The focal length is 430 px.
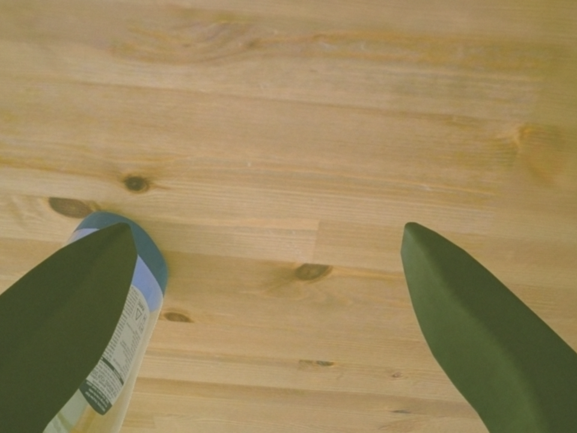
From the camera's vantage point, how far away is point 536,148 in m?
0.279

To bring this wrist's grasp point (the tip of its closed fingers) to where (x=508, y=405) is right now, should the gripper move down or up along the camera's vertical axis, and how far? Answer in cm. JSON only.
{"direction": "down", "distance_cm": 2.6}

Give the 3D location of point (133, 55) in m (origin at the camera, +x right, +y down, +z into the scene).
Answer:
(-0.090, -0.093, 0.248)

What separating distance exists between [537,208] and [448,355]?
0.832 feet

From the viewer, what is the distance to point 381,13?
0.755 feet

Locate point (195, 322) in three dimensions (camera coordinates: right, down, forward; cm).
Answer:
(-8.9, 10.0, 40.7)

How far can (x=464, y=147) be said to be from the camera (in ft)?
0.917

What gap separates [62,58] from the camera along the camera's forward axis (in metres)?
0.250

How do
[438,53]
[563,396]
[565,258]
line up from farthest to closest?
[565,258] > [438,53] > [563,396]

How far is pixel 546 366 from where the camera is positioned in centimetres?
8.1

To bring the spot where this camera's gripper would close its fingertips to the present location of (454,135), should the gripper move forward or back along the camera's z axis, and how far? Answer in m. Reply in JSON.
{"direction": "forward", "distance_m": 0.143}

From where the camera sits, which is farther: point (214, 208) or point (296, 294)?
point (296, 294)

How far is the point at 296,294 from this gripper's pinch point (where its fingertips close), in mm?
253

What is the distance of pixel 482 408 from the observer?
0.303 feet

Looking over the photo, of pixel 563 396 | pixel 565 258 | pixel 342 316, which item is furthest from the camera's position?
pixel 342 316

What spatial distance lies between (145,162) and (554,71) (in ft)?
0.845

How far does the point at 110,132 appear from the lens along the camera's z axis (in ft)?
0.921

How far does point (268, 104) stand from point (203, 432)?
0.462 metres

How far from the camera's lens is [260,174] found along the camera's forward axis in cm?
29.8

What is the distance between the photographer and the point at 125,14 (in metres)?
0.234

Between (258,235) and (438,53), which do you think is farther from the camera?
(258,235)

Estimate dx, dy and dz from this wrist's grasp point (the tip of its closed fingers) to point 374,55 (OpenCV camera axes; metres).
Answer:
(0.054, -0.102, 0.113)

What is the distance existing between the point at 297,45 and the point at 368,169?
0.096 metres

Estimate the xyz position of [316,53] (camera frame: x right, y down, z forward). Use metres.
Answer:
(0.016, -0.092, 0.244)

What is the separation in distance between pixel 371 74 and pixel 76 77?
0.576ft

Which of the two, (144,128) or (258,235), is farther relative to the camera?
(258,235)

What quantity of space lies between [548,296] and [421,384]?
16.6cm
